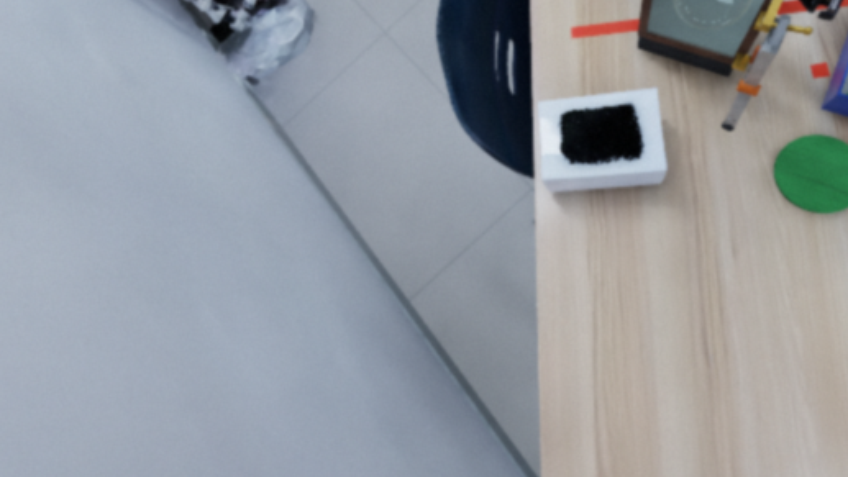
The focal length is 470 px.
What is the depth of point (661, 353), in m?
0.61
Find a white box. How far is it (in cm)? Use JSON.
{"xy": [651, 158], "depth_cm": 59.3}
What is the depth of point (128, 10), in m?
1.37
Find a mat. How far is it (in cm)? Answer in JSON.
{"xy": [837, 176], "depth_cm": 60.4}
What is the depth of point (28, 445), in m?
0.41
